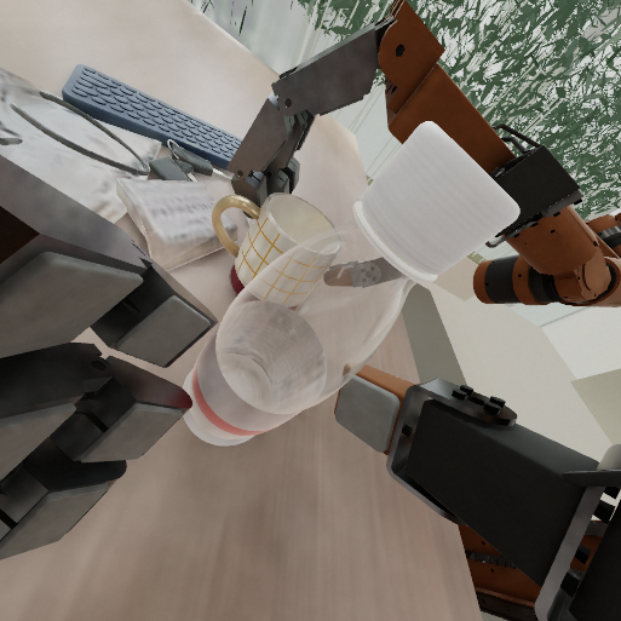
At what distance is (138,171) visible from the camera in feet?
0.82

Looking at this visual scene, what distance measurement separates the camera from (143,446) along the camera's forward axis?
90 millimetres

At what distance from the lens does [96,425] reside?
0.249ft

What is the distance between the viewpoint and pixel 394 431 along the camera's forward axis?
86 mm

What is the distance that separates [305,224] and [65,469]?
253 millimetres

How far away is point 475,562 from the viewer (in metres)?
0.49

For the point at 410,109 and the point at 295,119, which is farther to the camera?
the point at 295,119

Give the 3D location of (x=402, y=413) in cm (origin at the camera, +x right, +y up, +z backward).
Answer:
(3.2, -3.7, -8.5)

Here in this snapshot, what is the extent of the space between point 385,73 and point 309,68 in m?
0.05

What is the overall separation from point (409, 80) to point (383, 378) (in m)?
0.18

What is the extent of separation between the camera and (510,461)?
0.06 meters

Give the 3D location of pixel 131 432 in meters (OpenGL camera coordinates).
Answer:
(-0.067, -0.046, -0.082)

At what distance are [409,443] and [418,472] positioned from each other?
0.01m

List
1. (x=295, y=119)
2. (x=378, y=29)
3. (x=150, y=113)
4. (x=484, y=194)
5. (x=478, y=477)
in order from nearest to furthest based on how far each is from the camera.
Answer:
(x=484, y=194), (x=478, y=477), (x=378, y=29), (x=295, y=119), (x=150, y=113)

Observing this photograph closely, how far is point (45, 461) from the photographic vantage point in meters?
0.07

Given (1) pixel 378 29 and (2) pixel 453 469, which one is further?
(1) pixel 378 29

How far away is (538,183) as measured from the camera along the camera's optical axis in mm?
150
